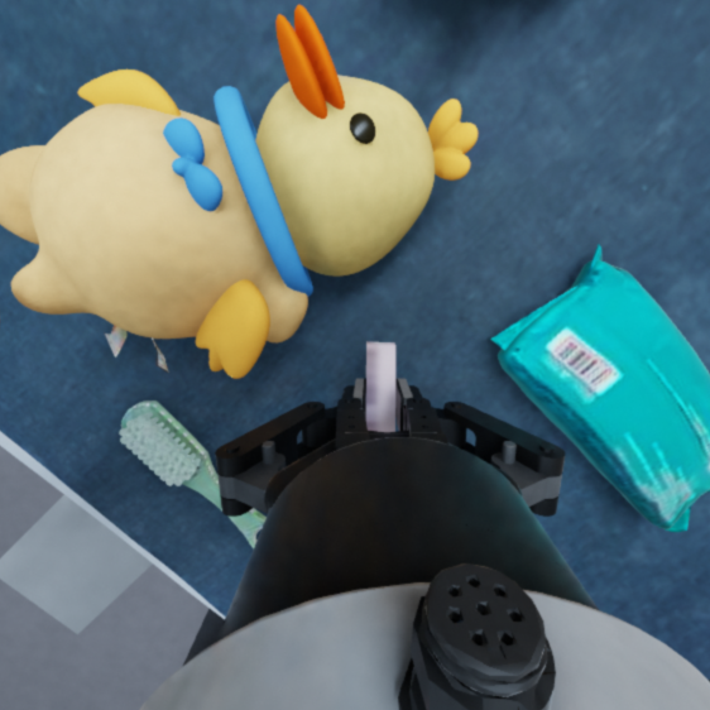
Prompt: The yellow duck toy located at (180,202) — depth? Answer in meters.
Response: 0.136 m

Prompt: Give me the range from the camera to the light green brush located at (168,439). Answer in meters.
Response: 0.248 m

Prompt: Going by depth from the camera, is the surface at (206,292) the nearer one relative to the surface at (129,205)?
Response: no

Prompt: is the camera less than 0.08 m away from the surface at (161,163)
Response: no

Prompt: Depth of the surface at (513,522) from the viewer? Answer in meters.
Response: 0.061 m

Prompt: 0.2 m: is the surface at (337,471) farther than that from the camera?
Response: no

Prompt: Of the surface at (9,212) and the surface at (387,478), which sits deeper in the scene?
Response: the surface at (9,212)

